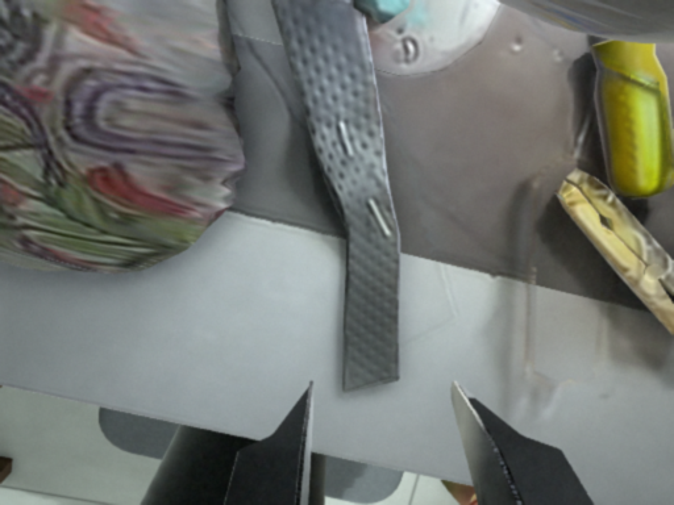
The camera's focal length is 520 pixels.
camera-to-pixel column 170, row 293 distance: 18.3 centimeters
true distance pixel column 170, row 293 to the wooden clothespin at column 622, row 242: 15.1 centimeters
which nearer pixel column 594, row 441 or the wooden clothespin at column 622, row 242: The wooden clothespin at column 622, row 242
